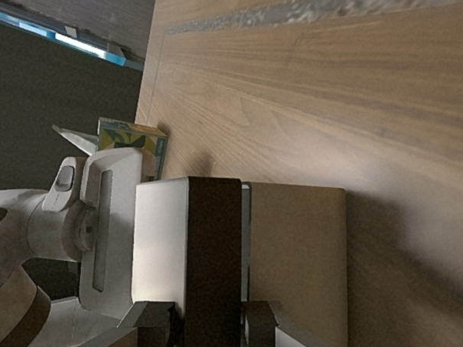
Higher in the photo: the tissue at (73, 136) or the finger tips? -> The tissue at (73, 136).
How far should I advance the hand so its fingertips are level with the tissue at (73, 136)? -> 297 millimeters.
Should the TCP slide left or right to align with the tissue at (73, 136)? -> Left.
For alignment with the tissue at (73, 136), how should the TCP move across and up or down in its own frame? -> 260 millimeters left / 149 millimeters up.
